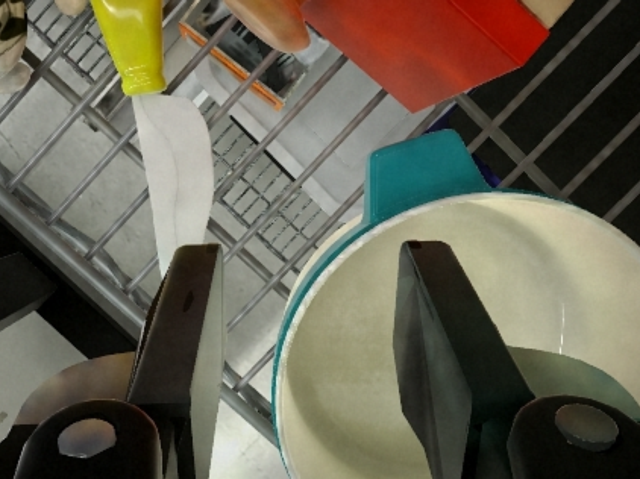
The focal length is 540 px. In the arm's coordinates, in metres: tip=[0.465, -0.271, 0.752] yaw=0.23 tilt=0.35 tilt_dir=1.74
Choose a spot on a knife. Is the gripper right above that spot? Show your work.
Knife: at (175, 138)
Spot straight below the gripper: (273, 186)
Offset right in the image ≈ -0.042 m
Offset up in the image ≈ 0.034 m
Image right, in the arm's axes = (cos(yaw), sin(yaw)) = (cos(0.23), sin(0.23)) = (0.974, 0.228)
Image up, in the arm's axes = (-sin(yaw), cos(yaw)) = (-0.228, 0.974)
Move = offset right · image right + offset up · image up = -0.042 · (0.974, 0.228) + 0.034 · (-0.228, 0.974) = (-0.049, 0.024) m
Target = tip + move = (0.465, -0.271) + (-0.049, 0.024) = (0.416, -0.247) m
Length of the move = √((-0.049)² + 0.024²) = 0.055 m
Lined up (within 0.02 m)? 0.055 ≥ 0.02, so no
